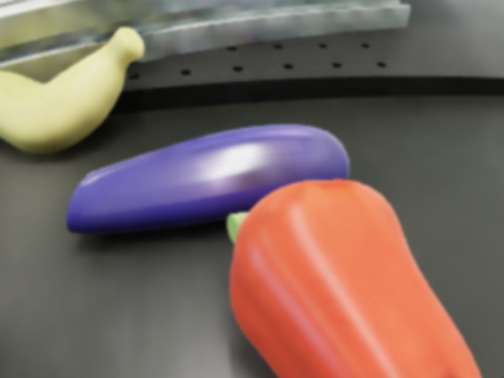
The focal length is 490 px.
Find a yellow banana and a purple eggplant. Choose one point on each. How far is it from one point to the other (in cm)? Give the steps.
Yellow banana: at (45, 128), depth ≈ 16.8 cm
Purple eggplant: at (181, 200), depth ≈ 14.8 cm
Offset across the image ≈ 7.1 cm
Depth offset = 16.8 - 14.8 = 2.0 cm
Distance = √(offset across the image² + depth offset²) = √(7.1² + 2.0²) = 7.4 cm
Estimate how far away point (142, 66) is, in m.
0.224
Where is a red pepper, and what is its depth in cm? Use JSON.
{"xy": [386, 364], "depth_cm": 8.3}
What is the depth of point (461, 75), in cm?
25.3
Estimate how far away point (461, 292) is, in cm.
15.5
